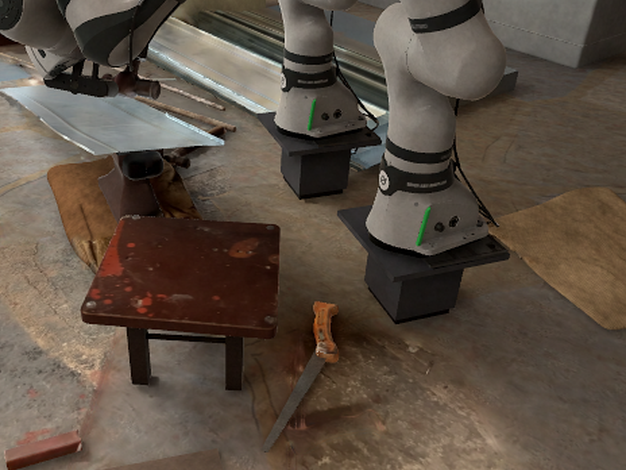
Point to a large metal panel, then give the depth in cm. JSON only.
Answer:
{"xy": [124, 134], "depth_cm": 130.4}

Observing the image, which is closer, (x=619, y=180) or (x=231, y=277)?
(x=231, y=277)

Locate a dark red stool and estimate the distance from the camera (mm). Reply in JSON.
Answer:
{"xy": [158, 261], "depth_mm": 1093}

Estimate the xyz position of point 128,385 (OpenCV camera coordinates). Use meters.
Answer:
(-0.313, 0.256, 1.122)

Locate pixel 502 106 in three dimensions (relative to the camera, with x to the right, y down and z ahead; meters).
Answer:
(0.640, -0.436, 2.329)

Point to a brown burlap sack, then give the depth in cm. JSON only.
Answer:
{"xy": [602, 266], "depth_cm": 151.1}

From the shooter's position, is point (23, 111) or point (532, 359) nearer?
point (532, 359)

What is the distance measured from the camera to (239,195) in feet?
5.556

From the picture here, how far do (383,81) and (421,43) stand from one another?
1.211m

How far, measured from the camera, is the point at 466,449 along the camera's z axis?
42.30 inches

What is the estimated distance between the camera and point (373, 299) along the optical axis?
1.377 metres

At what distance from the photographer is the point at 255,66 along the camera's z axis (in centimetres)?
223.9

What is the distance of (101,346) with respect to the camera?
119.6 centimetres

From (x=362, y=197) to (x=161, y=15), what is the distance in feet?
3.026

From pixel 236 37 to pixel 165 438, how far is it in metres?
1.893

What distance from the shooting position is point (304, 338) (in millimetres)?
1260

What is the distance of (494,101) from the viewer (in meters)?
2.356

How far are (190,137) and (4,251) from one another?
0.509m

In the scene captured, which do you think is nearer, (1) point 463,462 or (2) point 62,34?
(2) point 62,34

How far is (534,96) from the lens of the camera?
2.425 metres
